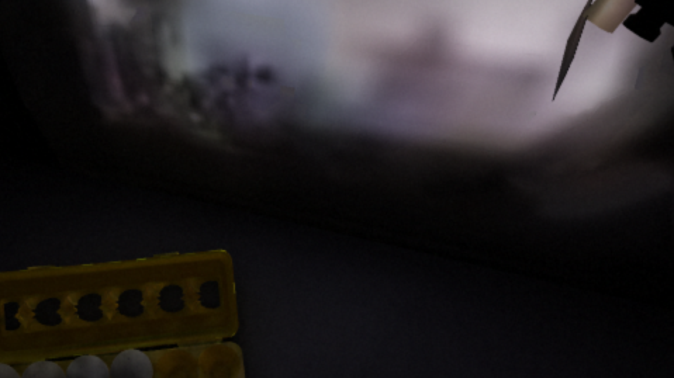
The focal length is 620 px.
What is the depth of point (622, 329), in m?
0.675
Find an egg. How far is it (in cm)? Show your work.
Location: (87, 375)
Edges: (64, 377), (109, 377)
Span in pixels = 109 - 64 = 45 px
Real span: about 4.2 cm
Depth = focal length * real span / span in pixels = 620 * 4.2 / 45 = 57.9 cm
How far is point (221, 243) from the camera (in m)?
0.747
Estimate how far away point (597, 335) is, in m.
0.671
